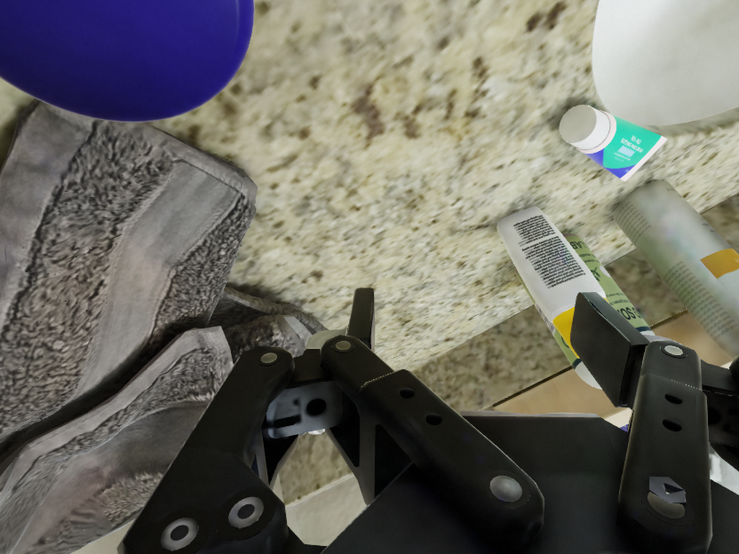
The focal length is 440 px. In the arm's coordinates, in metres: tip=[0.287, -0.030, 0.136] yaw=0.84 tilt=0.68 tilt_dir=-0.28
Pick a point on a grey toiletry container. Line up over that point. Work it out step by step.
Grey toiletry container: pixel (736, 292)
Spot straight below the gripper: (376, 121)
Gap right in the image ≈ 0.230 m
Gap up in the image ≈ -0.124 m
Image right, in the arm's axes = (cos(yaw), sin(yaw)) = (cos(0.84), sin(0.84)) = (0.667, 0.745)
Image up, in the arm's axes = (-sin(yaw), cos(yaw)) = (-0.745, 0.667)
Move = gap right · image right + gap up · image up = 0.230 · (0.667, 0.745) + (-0.124) · (-0.745, 0.667) = (0.246, 0.089) m
New position = tip + move = (0.287, -0.030) + (0.246, 0.089) = (0.533, 0.059) m
Distance to move = √(0.246² + 0.089²) = 0.262 m
Lined up before the move (within 0.02 m)? 0.262 ≥ 0.02, so no
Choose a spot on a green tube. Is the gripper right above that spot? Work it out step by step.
Green tube: pixel (622, 145)
Spot straight below the gripper: (376, 121)
Gap right in the image ≈ 0.160 m
Gap up in the image ≈ -0.044 m
Image right, in the arm's axes = (cos(yaw), sin(yaw)) = (cos(0.84), sin(0.84)) = (0.667, 0.745)
Image up, in the arm's axes = (-sin(yaw), cos(yaw)) = (-0.745, 0.667)
Move = gap right · image right + gap up · image up = 0.160 · (0.667, 0.745) + (-0.044) · (-0.745, 0.667) = (0.140, 0.090) m
New position = tip + move = (0.287, -0.030) + (0.140, 0.090) = (0.427, 0.060) m
Distance to move = √(0.140² + 0.090²) = 0.166 m
Lined up (within 0.02 m)? 0.166 ≥ 0.02, so no
